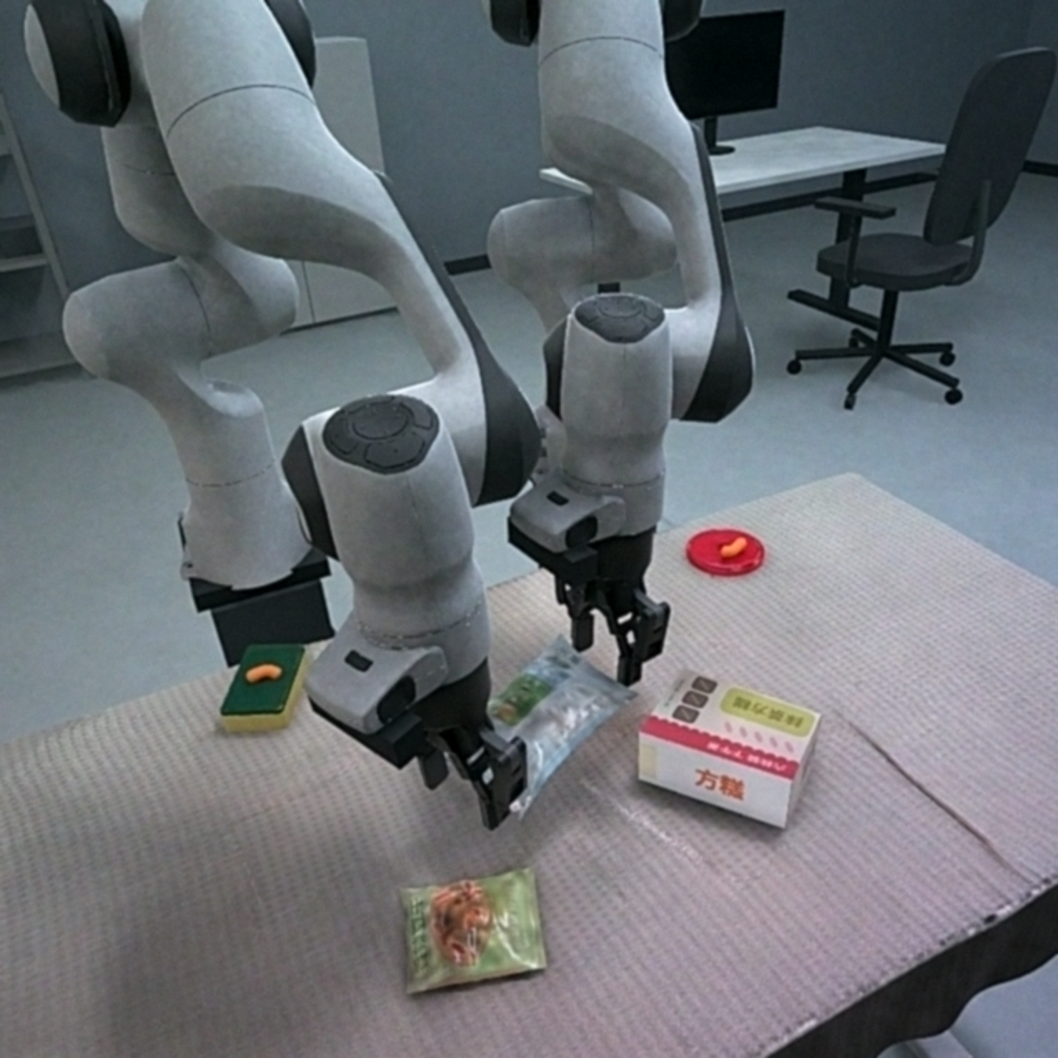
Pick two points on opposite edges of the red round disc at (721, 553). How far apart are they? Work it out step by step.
True size ≈ 9.8 cm
Edge pixels: (686, 553), (764, 553)
Apparent size = 764 - 686 = 78 px
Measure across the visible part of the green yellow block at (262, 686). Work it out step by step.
True size ≈ 7.2 cm
Edge pixels: (234, 677), (297, 698)
Apparent size = √((297 - 234)² + (698 - 677)²) = 66 px
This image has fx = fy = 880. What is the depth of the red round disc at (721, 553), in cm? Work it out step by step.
Depth = focal length × true size / apparent size = 880 × 9.8 / 78 = 110.6 cm
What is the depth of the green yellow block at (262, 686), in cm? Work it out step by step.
Depth = focal length × true size / apparent size = 880 × 7.2 / 66 = 96.0 cm
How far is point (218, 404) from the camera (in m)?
1.00
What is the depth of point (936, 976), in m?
0.70
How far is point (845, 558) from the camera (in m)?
1.12
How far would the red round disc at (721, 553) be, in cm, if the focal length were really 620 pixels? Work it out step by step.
Depth = focal length × true size / apparent size = 620 × 9.8 / 78 = 77.9 cm
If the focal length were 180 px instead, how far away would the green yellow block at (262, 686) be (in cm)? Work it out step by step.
Depth = focal length × true size / apparent size = 180 × 7.2 / 66 = 19.6 cm
